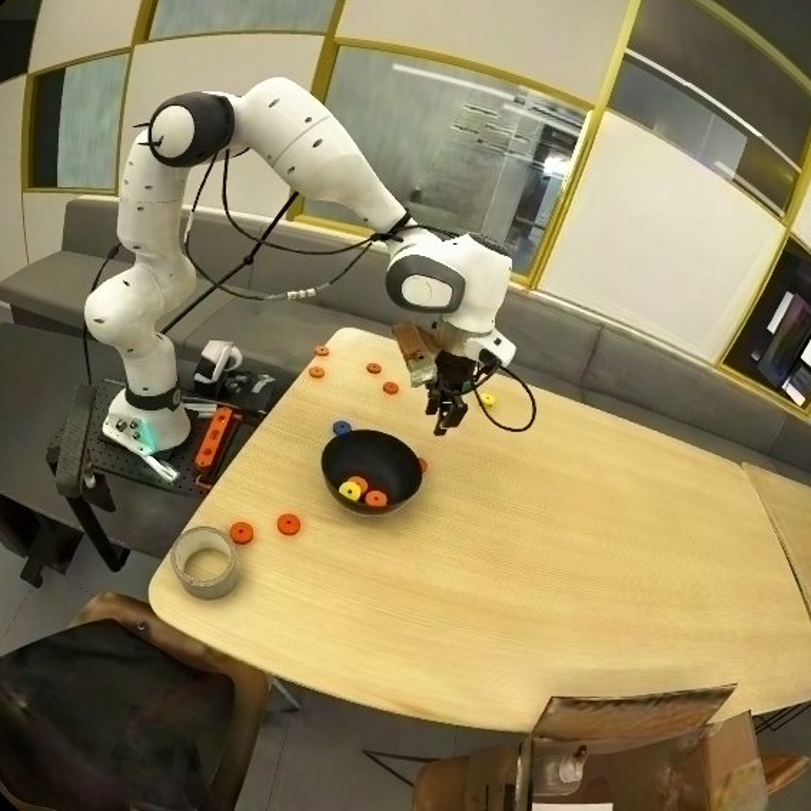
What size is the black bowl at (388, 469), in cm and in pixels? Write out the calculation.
Real span ≈ 17.0 cm
Edges: (321, 472), (421, 472)
Span in pixels = 421 - 321 = 100 px
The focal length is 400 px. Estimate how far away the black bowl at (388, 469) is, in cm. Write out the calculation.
Depth = focal length * real span / span in pixels = 400 * 17.0 / 100 = 68.0 cm
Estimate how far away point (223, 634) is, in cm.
41.2
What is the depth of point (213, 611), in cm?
43.2
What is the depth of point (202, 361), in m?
0.950
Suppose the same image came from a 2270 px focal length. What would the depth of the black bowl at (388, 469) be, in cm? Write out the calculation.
Depth = focal length * real span / span in pixels = 2270 * 17.0 / 100 = 385.9 cm
